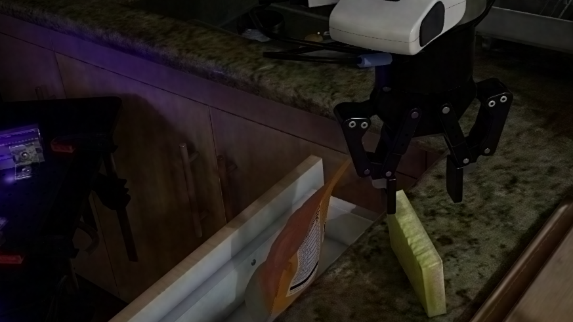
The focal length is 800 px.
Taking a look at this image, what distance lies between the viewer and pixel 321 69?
45.09 inches

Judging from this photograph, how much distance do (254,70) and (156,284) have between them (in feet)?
1.347

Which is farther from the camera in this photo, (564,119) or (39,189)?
(39,189)

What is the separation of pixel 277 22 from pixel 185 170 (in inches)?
17.65

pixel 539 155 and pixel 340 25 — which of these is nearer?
pixel 340 25

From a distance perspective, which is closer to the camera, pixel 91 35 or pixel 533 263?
pixel 533 263

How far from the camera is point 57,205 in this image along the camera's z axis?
112.0 cm

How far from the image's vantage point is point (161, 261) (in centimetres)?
165.5

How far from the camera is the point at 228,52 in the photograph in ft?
3.985

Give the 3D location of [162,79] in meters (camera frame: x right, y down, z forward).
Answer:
(-0.208, -0.137, 1.337)

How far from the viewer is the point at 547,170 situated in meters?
0.901

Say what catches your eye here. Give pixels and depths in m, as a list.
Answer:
- yellow sponge (418, 254): 0.709 m

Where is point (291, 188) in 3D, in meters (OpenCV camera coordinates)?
(0.006, 0.034, 0.992)

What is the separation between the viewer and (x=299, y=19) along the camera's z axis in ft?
5.465

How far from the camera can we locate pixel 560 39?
1.018m

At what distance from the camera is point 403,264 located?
77.3 cm

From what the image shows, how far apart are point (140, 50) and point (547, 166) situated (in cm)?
67.4

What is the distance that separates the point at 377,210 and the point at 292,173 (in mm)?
207
